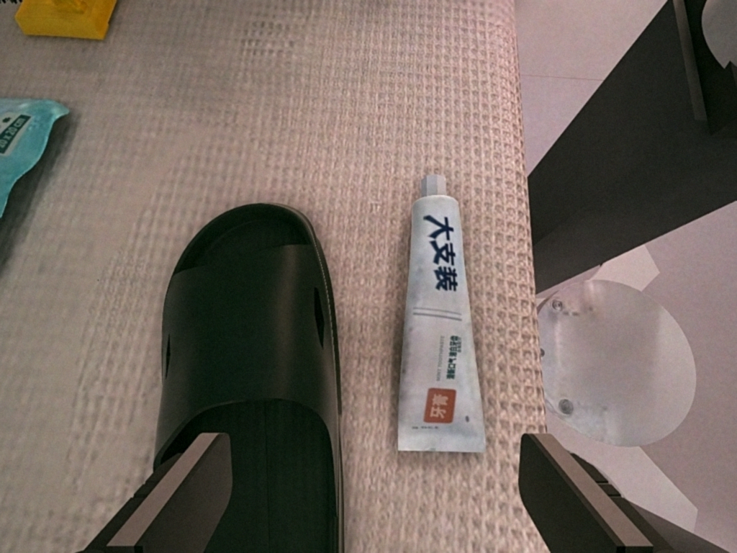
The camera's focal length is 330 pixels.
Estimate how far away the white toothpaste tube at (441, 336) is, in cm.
21.3
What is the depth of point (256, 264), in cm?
19.5
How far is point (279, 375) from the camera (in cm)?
15.4
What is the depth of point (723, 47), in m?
0.258
